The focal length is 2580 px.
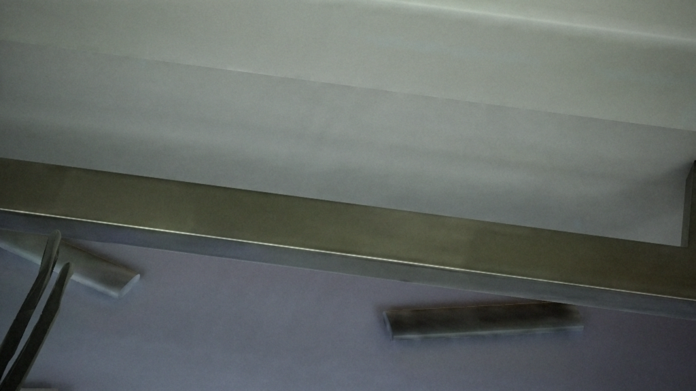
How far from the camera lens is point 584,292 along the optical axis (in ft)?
1.798

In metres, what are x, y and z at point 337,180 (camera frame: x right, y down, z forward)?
(-0.002, -0.004, 0.592)

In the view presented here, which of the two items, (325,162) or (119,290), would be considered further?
(119,290)

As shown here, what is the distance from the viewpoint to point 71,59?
0.549 m

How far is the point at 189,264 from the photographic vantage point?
69.6cm

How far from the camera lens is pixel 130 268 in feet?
2.268

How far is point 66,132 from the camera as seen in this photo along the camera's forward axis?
1.921 feet

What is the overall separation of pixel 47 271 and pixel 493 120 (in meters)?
0.197

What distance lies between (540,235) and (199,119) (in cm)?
8.1

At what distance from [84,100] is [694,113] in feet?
0.509

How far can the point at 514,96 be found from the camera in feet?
1.555

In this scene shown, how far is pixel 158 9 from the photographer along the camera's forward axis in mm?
458

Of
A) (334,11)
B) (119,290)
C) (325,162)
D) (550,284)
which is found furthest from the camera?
(119,290)

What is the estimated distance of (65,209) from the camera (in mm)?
546

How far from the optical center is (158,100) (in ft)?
1.847

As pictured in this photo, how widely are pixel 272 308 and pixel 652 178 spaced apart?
148mm

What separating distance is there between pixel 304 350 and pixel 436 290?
47 mm

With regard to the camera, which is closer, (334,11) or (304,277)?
(334,11)

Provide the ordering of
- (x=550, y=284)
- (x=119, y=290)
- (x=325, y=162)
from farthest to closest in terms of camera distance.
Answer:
1. (x=119, y=290)
2. (x=325, y=162)
3. (x=550, y=284)

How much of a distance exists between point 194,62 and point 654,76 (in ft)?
0.279

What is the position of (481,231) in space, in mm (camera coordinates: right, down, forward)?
(28, 8, 548)

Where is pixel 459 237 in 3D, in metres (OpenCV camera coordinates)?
(0.024, 0.009, 0.548)
